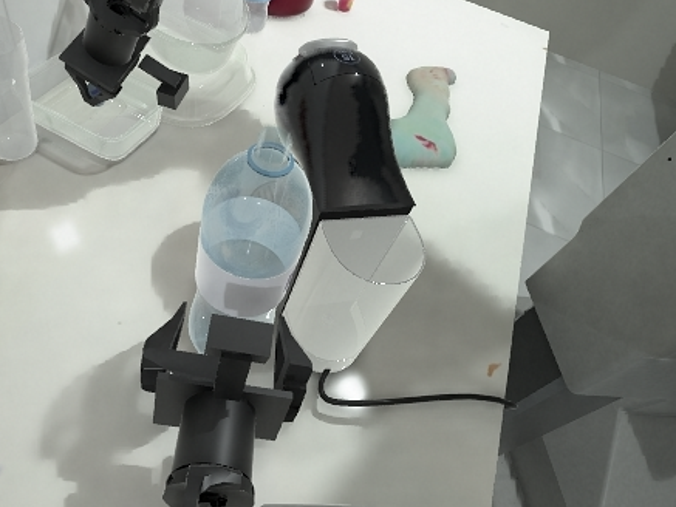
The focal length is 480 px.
Q1. which one closer to camera, point (415, 141) or point (294, 84)? Answer in JSON.
A1. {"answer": "point (294, 84)"}

Q2. Is the clear plastic water tank located at (367, 271) less than 400 mm out from the lens? Answer in JSON.
A2. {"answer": false}

Q3. What's the depth of the blue water bottle located at (246, 265) in this frame? Use millimeters. Answer in JSON.
A3. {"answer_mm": 346}

Q4. Guess how far point (228, 348) is from the lens. Use millimeters. Answer in JSON.
A4. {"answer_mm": 303}

Q5. Can you measure point (228, 348) to the clear plastic water tank located at (367, 271)? Use millimeters. Answer in JSON.
A5. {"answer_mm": 232}

Q6. Which is the closer of the two, point (642, 479) or point (320, 116)? Answer in JSON.
A6. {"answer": "point (320, 116)"}

Q7. Say which is nearer to the lens: point (407, 158) or point (590, 316). Answer in JSON.
A7. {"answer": "point (590, 316)"}

